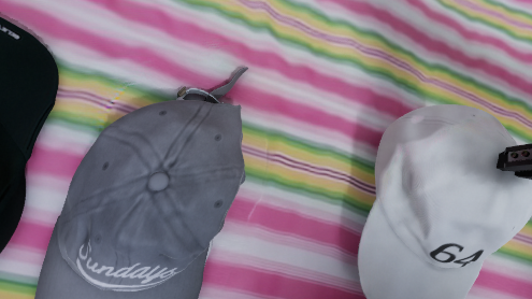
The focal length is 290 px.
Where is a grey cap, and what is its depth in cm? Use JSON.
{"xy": [161, 178], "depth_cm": 24.0}
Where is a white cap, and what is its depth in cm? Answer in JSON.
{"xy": [428, 186], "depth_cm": 31.2}
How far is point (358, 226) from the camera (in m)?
0.408
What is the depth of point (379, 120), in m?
0.453
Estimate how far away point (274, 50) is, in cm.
43.2
